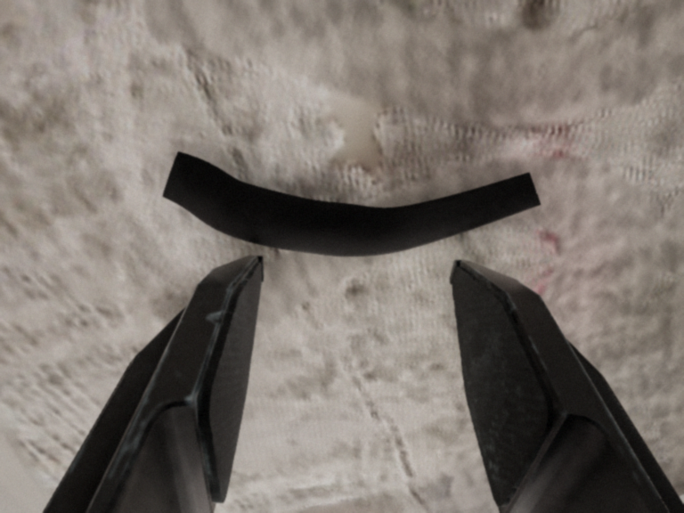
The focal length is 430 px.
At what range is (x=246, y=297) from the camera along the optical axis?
0.081 metres

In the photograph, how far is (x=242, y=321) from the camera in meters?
0.079

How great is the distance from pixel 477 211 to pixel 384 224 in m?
0.021

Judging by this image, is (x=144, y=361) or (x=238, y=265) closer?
(x=144, y=361)

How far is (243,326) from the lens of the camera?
0.080 m

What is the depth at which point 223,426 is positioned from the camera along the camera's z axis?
0.067 metres

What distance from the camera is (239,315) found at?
7.5 centimetres

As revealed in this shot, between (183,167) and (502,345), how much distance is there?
0.228ft

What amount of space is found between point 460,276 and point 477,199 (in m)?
0.018

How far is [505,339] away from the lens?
73 mm

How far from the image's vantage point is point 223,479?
0.068 m

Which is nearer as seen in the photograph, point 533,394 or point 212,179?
point 533,394

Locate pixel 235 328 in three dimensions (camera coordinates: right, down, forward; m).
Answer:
(-0.018, 0.012, 0.072)

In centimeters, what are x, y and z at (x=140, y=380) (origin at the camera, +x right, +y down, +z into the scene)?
(-3.0, 1.8, 6.3)

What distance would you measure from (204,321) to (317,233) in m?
0.039

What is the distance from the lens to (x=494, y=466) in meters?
0.074
